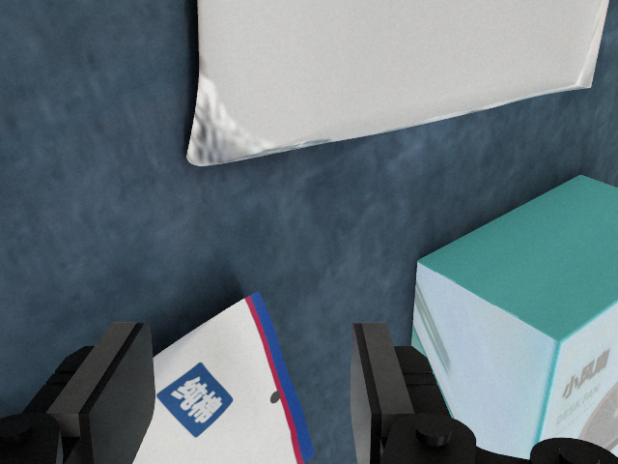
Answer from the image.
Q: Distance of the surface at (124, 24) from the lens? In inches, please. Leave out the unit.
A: 8.6
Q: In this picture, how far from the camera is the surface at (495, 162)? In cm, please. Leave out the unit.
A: 38.7
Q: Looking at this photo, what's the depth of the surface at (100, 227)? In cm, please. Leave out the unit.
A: 24.2
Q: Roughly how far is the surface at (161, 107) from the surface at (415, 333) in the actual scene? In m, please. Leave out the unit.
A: 0.224
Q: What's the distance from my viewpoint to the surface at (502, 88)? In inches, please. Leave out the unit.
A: 12.5
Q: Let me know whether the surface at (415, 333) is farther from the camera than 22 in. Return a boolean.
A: false
